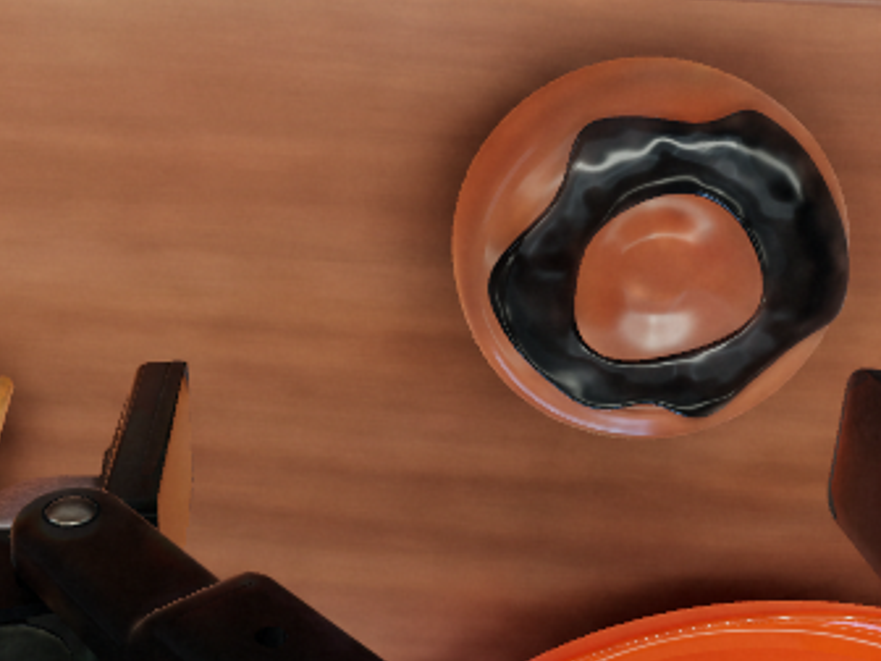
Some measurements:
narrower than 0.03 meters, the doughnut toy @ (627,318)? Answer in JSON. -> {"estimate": false}
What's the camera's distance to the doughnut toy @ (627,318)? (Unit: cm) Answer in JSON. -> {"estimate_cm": 18.4}
